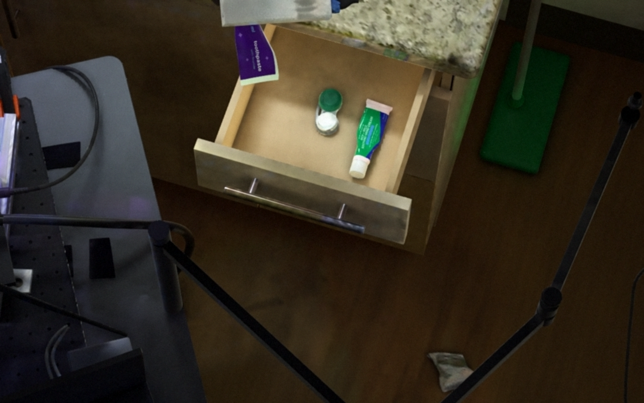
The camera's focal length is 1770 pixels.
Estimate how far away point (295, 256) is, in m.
3.143
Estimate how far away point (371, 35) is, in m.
2.379
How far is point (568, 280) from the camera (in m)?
3.130
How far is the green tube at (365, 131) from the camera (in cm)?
245.1
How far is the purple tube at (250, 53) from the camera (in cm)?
231.1
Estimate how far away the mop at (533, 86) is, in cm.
330.0
